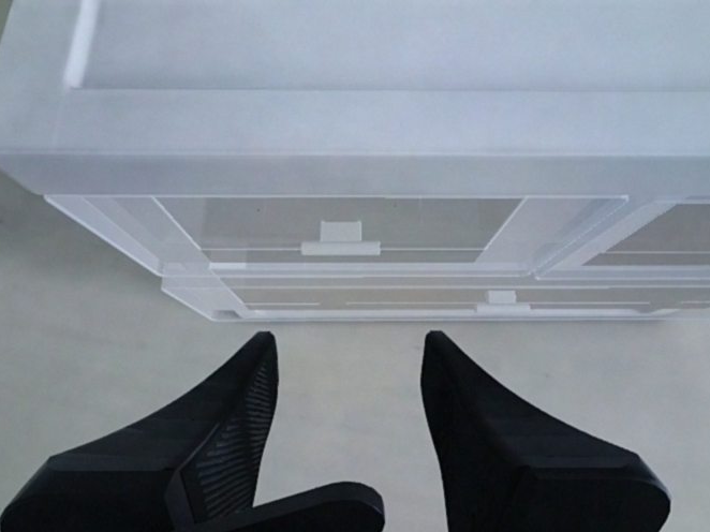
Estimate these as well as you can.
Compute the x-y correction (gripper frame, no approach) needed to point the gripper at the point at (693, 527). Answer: 24.9 cm to the right; 20.4 cm down
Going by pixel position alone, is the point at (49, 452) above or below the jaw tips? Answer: below
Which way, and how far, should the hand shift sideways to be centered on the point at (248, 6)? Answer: 2.8 cm to the left
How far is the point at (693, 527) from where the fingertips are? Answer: 33.0 cm
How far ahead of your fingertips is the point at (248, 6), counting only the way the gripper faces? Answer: 3.2 cm
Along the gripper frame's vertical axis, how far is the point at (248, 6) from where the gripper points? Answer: 9.5 cm up
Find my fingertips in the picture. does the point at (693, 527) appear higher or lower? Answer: lower
